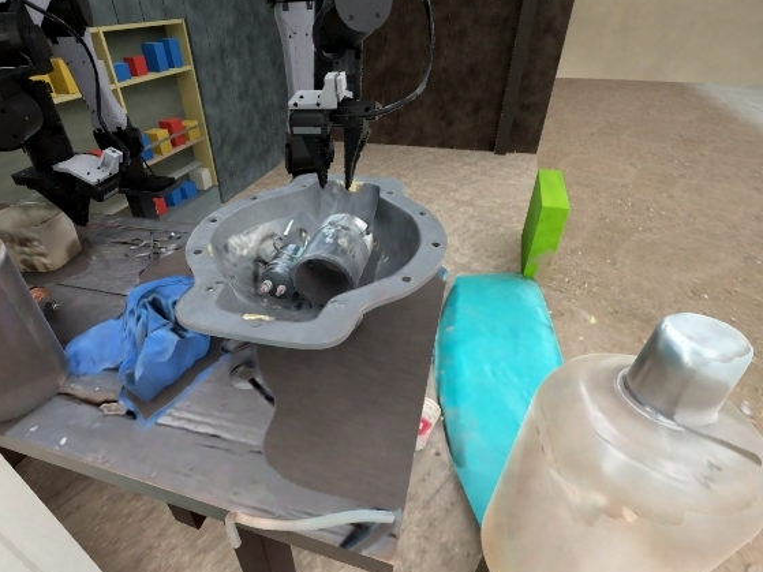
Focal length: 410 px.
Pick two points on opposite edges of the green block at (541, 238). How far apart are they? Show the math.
Physical span ≈ 53.2 cm
Edge pixels: (531, 280), (558, 170)
Apparent span = sqrt((558 - 531)^2 + (280 - 170)^2) = 113 px
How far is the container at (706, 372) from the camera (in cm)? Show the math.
Physical span ≈ 11.8 cm
Edge pixels: (659, 416), (715, 319)
Apparent span = sqrt((715 - 659)^2 + (416 - 319)^2) = 112 px
Depth = focal length * physical span / apparent span = 410 * 11.8 / 112 = 43.2 cm
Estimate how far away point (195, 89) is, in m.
2.15
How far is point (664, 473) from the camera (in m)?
0.42
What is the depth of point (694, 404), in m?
0.43
